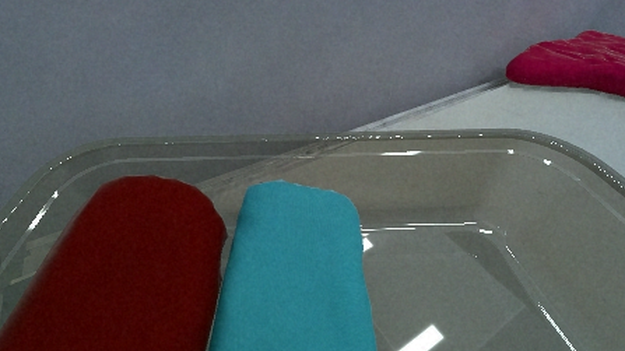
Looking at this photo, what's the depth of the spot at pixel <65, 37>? roughly 0.189 m
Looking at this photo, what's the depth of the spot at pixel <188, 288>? roughly 0.160 m
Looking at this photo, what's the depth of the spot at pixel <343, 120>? roughly 0.451 m
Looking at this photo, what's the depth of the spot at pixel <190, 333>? roughly 0.148 m
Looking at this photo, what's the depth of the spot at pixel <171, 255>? roughly 0.168 m
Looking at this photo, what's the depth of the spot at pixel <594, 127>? roughly 0.447 m
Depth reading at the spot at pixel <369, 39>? roughly 0.372 m
